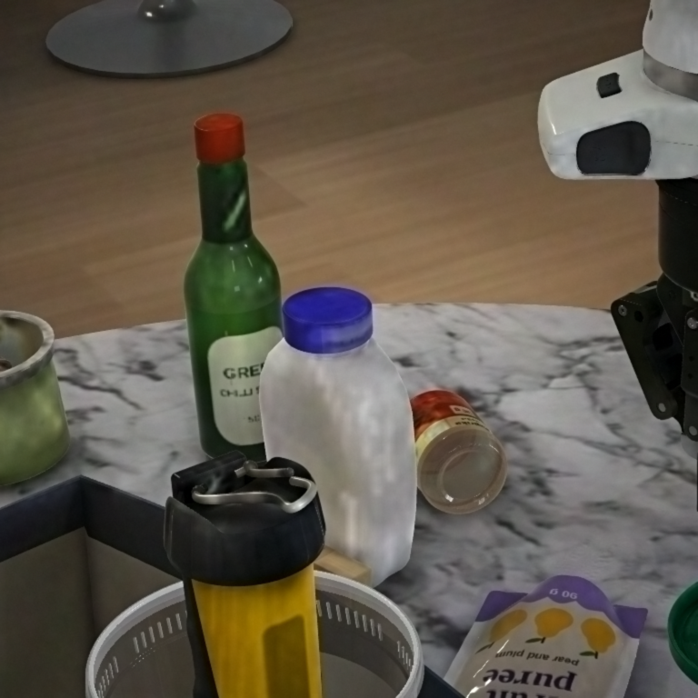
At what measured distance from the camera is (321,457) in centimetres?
111.0

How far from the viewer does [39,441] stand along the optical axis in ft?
4.093

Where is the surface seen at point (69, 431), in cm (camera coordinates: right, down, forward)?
(-14.4, 4.2, 128.2)

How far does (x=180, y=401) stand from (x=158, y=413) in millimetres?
16

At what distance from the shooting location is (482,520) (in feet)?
3.904

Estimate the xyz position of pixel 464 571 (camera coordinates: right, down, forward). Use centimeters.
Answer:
(5.4, 10.3, 115.1)

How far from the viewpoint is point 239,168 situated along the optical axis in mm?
1193

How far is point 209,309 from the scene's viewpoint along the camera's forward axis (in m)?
1.211

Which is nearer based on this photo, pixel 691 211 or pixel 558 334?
pixel 691 211

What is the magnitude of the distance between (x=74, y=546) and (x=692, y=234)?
0.951 ft

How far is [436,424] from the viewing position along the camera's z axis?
3.895 ft

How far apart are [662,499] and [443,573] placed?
0.120 m

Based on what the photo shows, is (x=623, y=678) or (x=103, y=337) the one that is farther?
(x=103, y=337)

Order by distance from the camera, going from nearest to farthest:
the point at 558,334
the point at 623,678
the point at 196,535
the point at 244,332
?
the point at 196,535
the point at 623,678
the point at 244,332
the point at 558,334

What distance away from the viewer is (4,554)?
99.4 cm

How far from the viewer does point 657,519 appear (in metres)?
1.181
